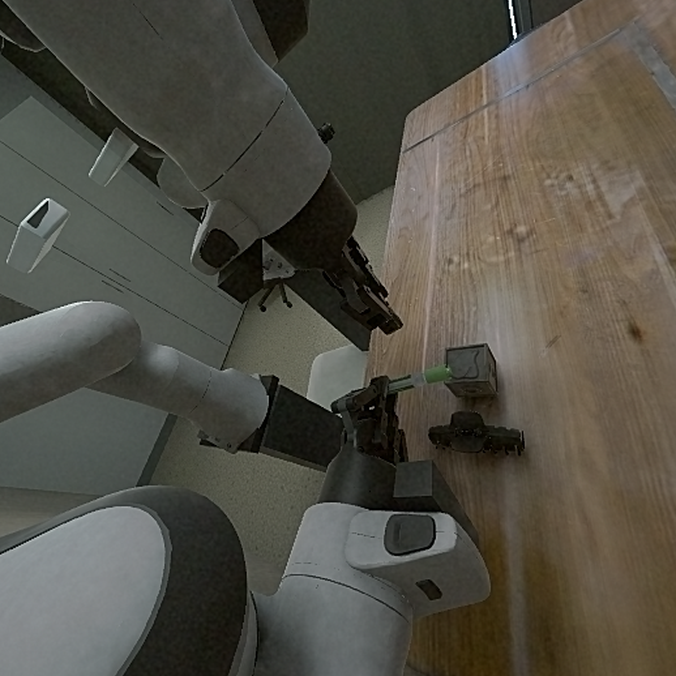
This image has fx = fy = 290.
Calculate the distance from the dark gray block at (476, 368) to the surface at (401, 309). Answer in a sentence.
Going straight from the dark gray block at (476, 368) to the surface at (401, 309) covers 22 centimetres.
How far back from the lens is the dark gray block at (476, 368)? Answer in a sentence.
From the lens, the dark gray block at (476, 368) is about 38 centimetres away.
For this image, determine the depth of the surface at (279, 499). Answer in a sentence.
The estimated depth of the surface at (279, 499) from the camera is 155 centimetres.
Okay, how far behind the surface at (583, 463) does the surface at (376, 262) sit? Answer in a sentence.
The surface at (376, 262) is more remote from the camera than the surface at (583, 463) by 175 centimetres.
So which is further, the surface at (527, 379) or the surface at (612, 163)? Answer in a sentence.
For the surface at (527, 379) versus the surface at (612, 163), the deeper object is the surface at (612, 163).
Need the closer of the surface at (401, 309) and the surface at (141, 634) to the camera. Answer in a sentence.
Looking at the surface at (401, 309) and the surface at (141, 634), the camera sits closer to the surface at (141, 634).
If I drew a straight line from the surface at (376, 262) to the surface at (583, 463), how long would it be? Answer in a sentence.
The distance of the surface at (376, 262) from the surface at (583, 463) is about 187 centimetres.
